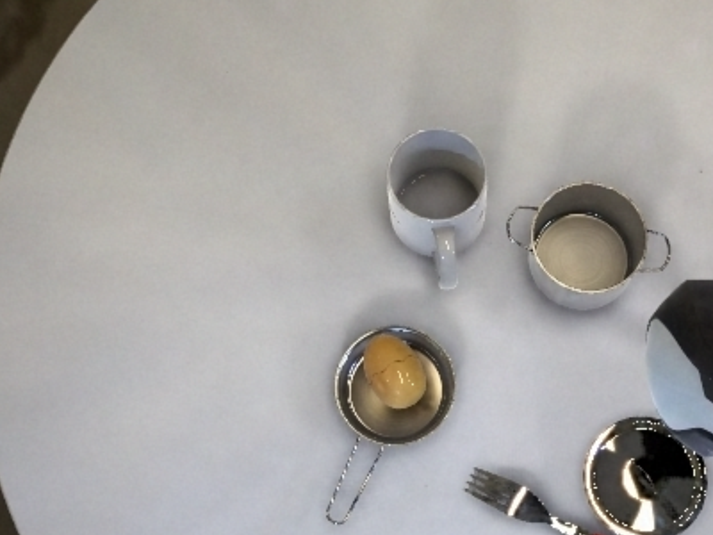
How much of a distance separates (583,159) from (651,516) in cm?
31.1

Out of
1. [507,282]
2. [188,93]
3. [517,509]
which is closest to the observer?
[517,509]

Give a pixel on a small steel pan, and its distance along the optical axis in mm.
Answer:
(360, 395), 1052 mm

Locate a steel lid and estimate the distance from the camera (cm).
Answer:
(671, 482), 101.2 cm

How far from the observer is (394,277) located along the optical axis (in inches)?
42.48

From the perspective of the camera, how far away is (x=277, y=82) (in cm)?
113.7

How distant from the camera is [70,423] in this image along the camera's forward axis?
1.06 m

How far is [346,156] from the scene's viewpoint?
1113 millimetres

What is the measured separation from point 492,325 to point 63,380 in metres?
0.36

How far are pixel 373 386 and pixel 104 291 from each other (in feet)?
0.83

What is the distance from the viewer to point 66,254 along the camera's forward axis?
1105 millimetres

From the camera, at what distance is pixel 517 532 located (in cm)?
101.3

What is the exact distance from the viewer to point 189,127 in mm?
1130

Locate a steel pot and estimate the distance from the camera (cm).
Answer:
(564, 263), 107.1 cm

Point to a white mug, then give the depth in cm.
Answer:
(448, 213), 108.5 cm

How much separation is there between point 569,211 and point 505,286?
87 mm

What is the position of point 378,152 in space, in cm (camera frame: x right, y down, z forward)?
(2.0, -10.2, 111.2)

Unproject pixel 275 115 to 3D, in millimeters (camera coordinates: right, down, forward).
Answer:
(-72, -136, 1128)

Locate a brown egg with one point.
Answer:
(380, 357)

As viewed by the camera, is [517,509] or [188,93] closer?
[517,509]

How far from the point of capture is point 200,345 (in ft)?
3.52

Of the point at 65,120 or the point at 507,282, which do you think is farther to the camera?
the point at 65,120
